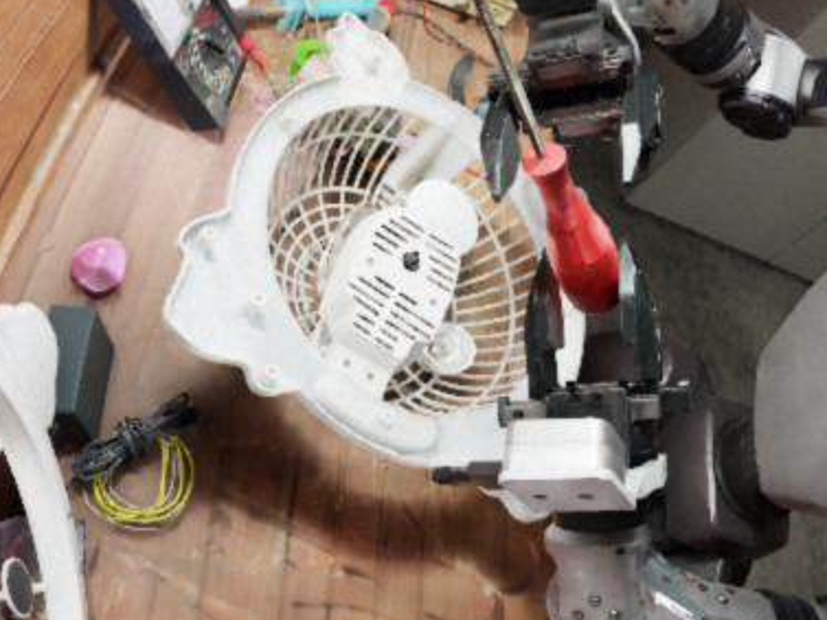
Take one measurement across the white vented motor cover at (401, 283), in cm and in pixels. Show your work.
True size ~ 7.7 cm
Edges: (340, 253), (447, 307)
Apparent size = sqrt((447 - 340)**2 + (307 - 253)**2) = 120 px
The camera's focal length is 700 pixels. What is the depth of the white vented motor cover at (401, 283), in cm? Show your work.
Depth = focal length * true size / apparent size = 700 * 7.7 / 120 = 44.9 cm
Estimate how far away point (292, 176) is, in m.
0.530
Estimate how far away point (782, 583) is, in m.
1.455
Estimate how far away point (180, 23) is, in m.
0.443
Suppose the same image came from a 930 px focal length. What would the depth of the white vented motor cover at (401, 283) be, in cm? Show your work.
Depth = focal length * true size / apparent size = 930 * 7.7 / 120 = 59.7 cm
